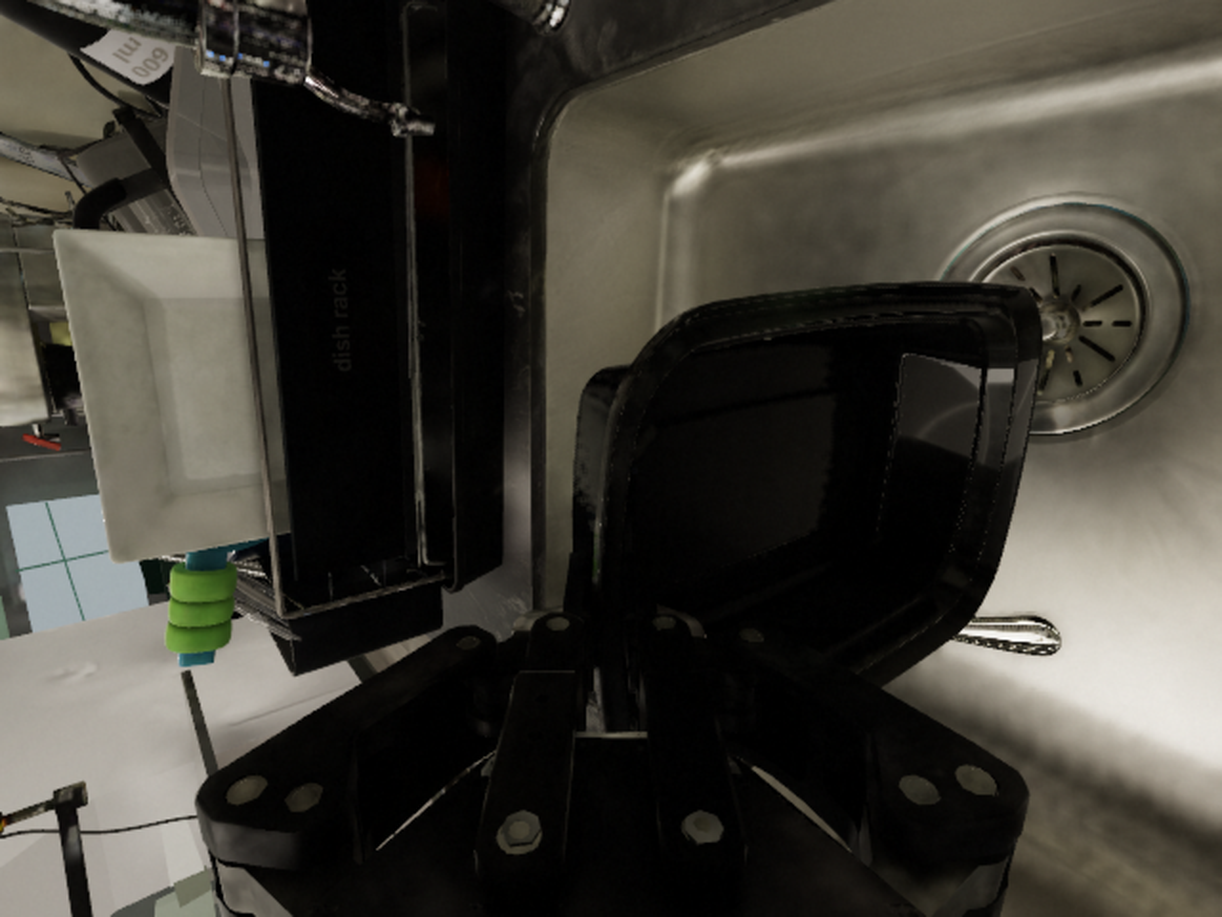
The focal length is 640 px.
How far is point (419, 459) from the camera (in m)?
0.455
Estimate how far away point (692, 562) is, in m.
0.244
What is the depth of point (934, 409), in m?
0.294
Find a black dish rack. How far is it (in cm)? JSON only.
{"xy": [363, 191], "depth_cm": 38.9}
